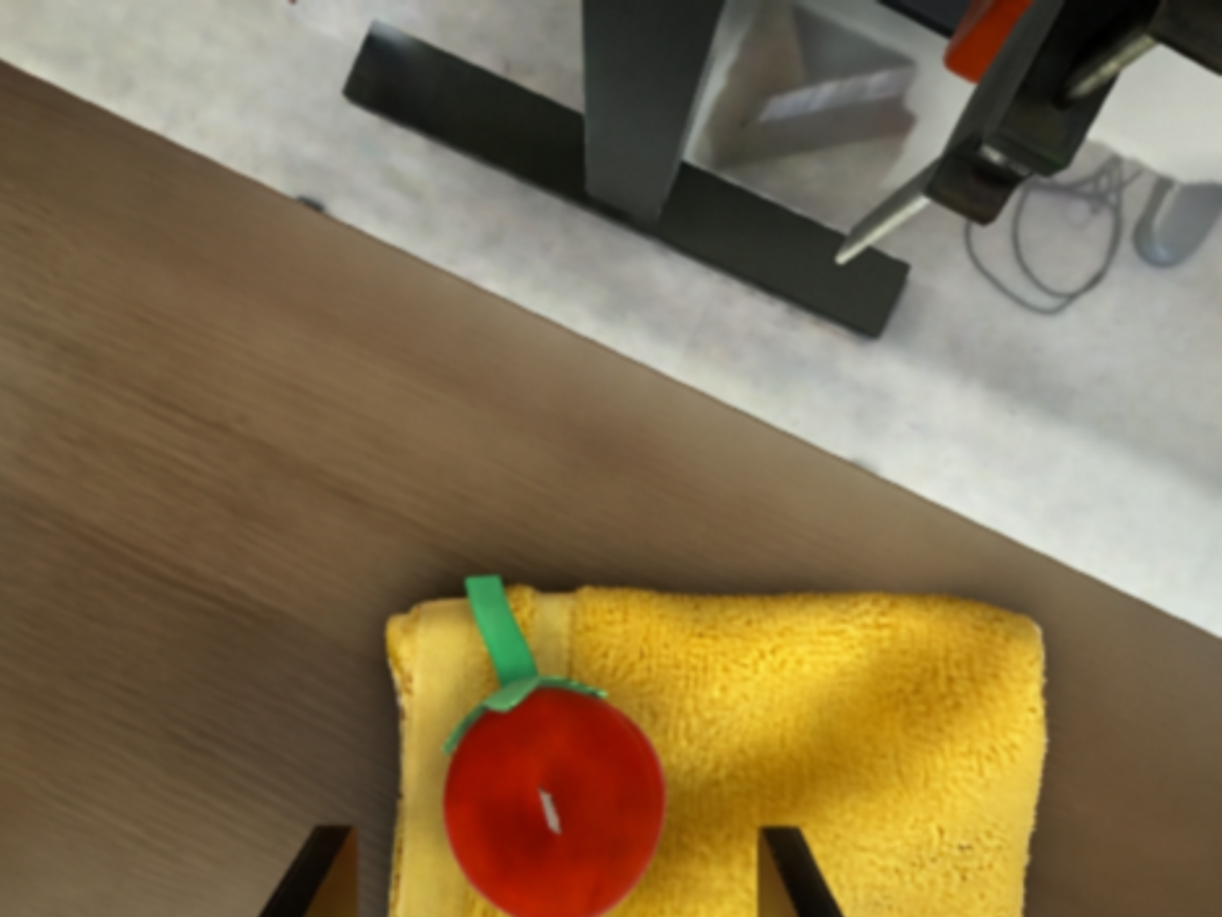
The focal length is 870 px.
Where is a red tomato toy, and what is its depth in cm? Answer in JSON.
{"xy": [533, 782], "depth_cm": 18.0}
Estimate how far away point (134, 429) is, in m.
0.242
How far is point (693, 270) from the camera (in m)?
0.934
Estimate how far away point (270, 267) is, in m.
0.239
